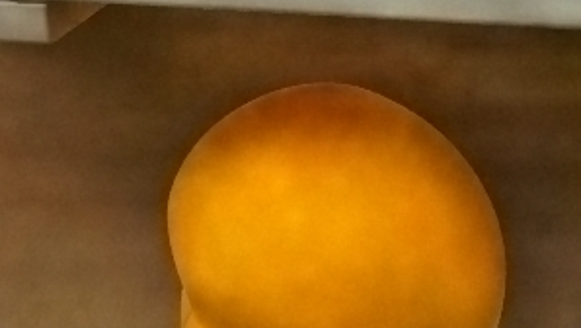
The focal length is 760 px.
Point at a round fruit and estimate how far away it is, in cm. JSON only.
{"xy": [336, 319], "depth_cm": 10.7}
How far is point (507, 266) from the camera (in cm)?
16.8
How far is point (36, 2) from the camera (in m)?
0.093
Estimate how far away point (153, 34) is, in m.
0.143
